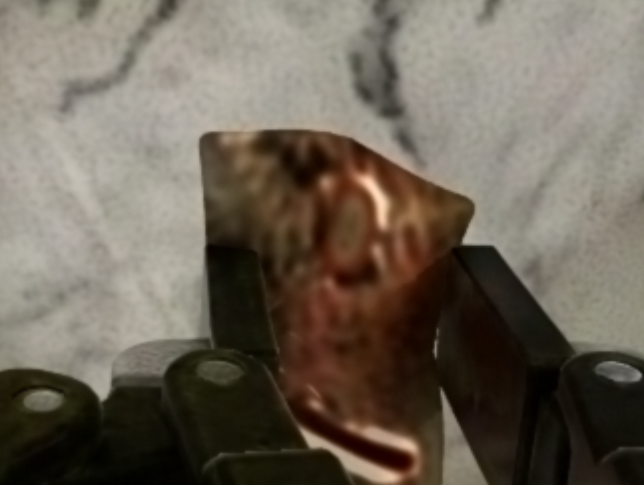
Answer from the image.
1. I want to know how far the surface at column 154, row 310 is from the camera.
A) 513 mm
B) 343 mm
B
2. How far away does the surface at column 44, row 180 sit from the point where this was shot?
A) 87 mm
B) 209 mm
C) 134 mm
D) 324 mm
D
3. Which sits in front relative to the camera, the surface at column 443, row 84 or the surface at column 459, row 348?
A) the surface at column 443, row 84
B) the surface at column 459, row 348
B
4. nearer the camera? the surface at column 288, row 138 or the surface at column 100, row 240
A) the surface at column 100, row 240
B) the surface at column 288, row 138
B
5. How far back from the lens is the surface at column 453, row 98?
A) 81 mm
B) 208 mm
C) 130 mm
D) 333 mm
D
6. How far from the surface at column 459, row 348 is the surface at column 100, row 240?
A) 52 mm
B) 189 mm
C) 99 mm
B
